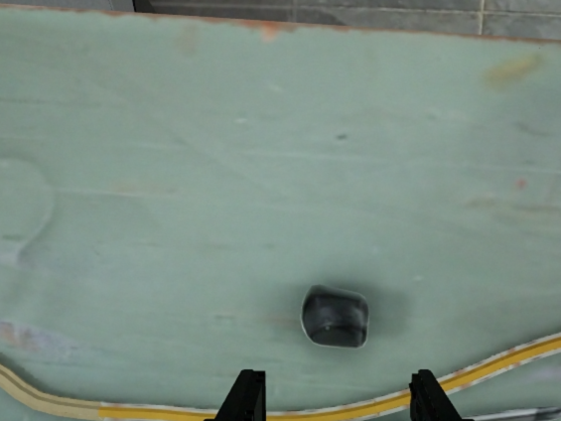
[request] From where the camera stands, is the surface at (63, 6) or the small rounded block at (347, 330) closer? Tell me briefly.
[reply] Looks like the small rounded block at (347, 330).
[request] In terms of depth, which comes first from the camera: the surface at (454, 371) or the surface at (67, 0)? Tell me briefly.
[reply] Going with the surface at (454, 371).
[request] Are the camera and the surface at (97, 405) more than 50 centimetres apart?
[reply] No.
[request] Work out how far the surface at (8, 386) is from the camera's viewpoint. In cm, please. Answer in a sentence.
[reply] It's 22.4 centimetres away.
